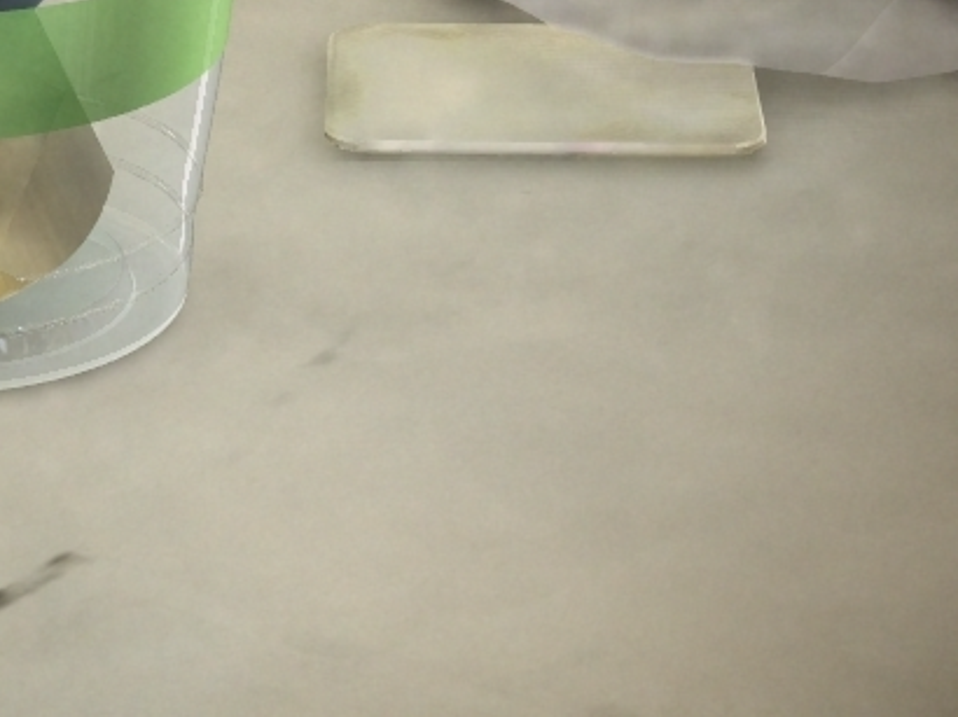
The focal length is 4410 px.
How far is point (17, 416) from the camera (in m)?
0.45
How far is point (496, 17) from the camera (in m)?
0.56
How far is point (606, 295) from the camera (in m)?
0.48
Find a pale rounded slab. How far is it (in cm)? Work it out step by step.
Position in the image: (508, 80)
Edges: (327, 87), (756, 92)
Apparent size = sqrt((756 - 327)^2 + (92 - 87)^2) = 429 px
Actual size: about 5.1 cm
Distance = focal length * actual size / apparent size = 4410 * 5.1 / 429 = 52.4 cm
